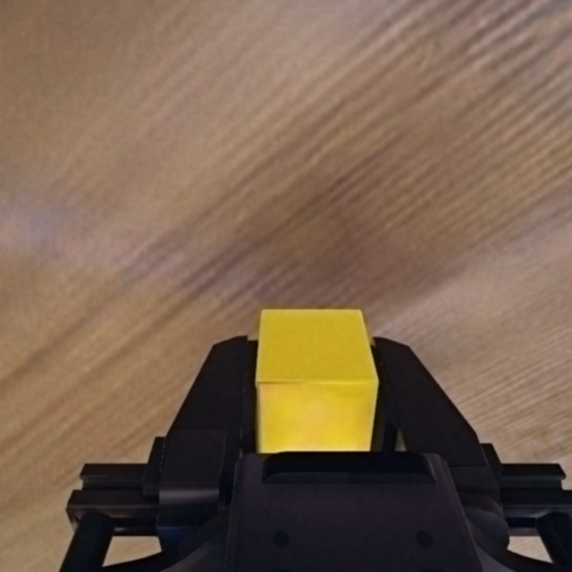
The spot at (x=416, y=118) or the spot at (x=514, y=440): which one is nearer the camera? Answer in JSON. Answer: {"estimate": "spot at (x=416, y=118)"}
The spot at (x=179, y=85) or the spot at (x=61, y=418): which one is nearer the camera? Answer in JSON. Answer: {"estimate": "spot at (x=179, y=85)"}
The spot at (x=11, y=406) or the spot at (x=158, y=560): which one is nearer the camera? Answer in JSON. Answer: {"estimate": "spot at (x=158, y=560)"}
